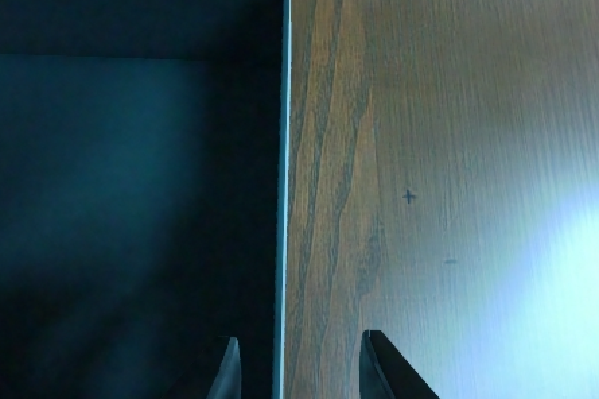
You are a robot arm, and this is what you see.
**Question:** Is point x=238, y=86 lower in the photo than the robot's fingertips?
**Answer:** no

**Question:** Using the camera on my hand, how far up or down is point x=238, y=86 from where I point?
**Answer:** up by 1.2 inches

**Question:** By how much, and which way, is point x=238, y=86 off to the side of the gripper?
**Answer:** left by 1.3 inches

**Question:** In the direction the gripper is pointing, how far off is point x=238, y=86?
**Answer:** 6.1 inches

